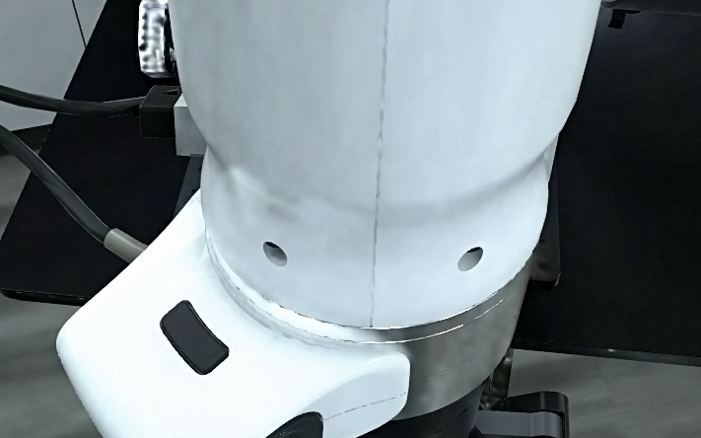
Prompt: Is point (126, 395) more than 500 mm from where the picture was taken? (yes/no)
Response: no

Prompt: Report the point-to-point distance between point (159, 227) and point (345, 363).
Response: Roughly 557 mm.

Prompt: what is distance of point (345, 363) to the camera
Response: Close to 218 mm.

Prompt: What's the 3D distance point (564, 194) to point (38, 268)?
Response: It's about 429 mm.

